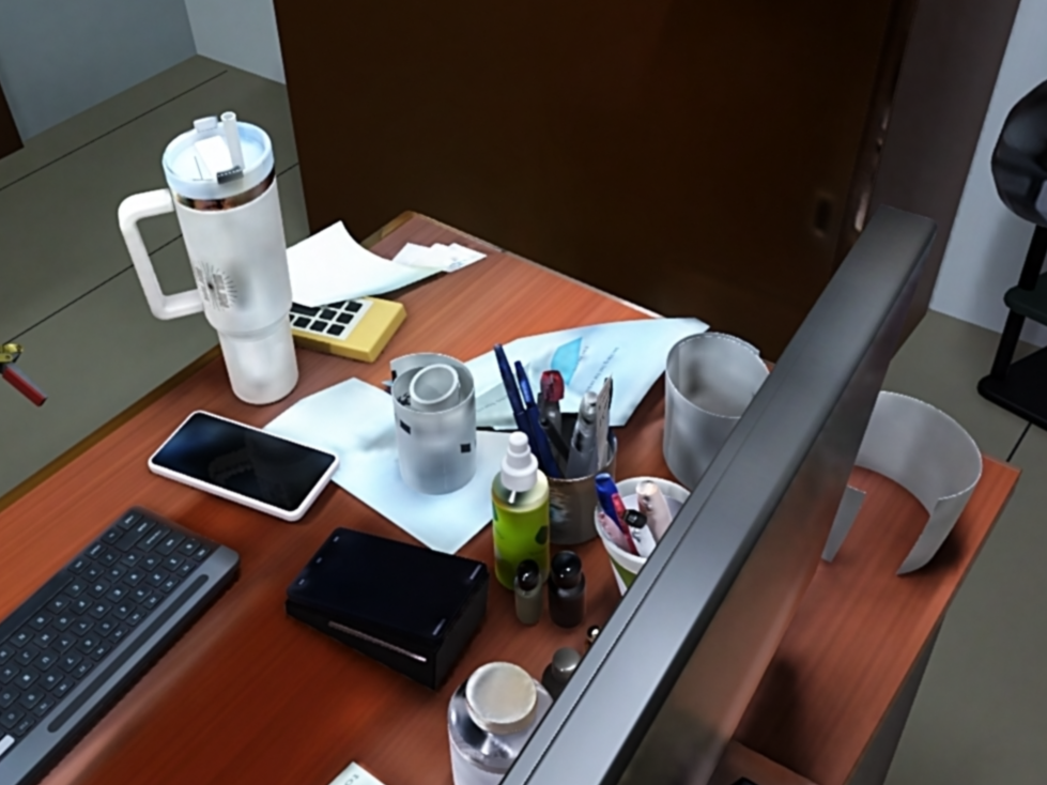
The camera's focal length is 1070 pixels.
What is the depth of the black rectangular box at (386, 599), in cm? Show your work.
True span ≈ 9.0 cm
Endpoints: (359, 652), (415, 545)
Apparent span = √((415 - 359)² + (652 - 545)²) = 121 px
Depth = focal length · true span / apparent span = 1070 · 9.0 / 121 = 79.6 cm
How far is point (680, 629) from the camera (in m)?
0.36
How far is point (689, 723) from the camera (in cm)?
43.2
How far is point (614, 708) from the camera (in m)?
0.34
